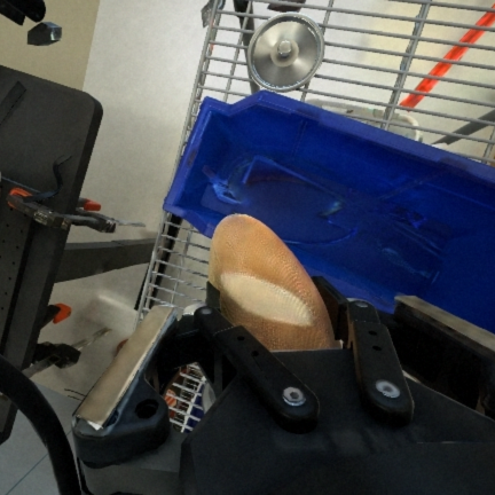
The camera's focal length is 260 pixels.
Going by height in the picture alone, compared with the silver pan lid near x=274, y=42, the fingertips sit lower.
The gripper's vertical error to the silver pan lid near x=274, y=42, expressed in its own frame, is 235 millimeters up.
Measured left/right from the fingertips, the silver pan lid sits 52 millimeters right.
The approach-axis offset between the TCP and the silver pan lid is 247 millimeters.
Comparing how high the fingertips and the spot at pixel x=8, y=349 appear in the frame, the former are higher.
